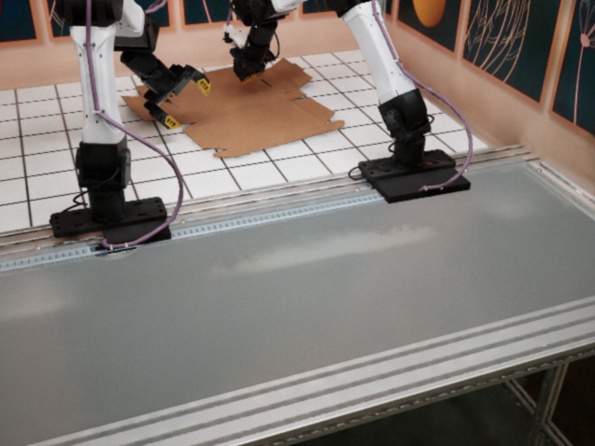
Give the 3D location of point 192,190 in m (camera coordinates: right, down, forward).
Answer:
(-0.209, -0.064, 1.377)

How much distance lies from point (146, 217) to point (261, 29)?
593mm

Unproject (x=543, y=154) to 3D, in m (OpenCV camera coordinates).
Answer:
(0.540, -0.151, 1.519)

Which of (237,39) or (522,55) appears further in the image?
(237,39)

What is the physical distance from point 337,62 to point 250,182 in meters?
0.741

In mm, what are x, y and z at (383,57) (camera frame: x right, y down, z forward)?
(169, -326, 1358)

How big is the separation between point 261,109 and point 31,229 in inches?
26.40

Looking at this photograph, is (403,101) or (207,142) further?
(207,142)

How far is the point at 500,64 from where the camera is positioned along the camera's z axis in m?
1.605

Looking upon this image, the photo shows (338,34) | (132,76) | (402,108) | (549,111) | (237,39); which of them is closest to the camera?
(402,108)

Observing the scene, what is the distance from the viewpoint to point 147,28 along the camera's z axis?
1.333m

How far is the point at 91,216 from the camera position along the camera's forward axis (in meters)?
1.225

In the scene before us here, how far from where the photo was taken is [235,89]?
1811 mm

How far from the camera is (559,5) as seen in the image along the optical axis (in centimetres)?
138.8

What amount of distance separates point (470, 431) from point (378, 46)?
108.7 cm

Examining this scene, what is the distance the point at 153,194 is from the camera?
1.362 m

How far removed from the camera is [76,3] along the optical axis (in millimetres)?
1072

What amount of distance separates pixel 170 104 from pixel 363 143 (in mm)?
506

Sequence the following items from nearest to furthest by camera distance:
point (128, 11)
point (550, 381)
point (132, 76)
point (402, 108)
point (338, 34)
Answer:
point (128, 11), point (402, 108), point (550, 381), point (132, 76), point (338, 34)

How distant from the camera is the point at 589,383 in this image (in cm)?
171.9

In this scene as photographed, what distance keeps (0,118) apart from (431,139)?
1.022 m

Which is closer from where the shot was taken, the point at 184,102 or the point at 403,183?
the point at 403,183

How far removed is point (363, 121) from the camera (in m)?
1.667
